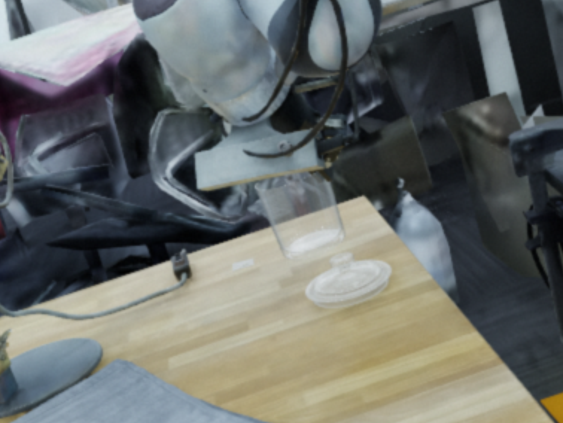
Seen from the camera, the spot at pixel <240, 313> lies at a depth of 96.0 centimetres.
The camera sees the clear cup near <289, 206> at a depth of 102.0 centimetres.
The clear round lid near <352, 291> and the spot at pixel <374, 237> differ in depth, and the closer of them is the clear round lid near <352, 291>.
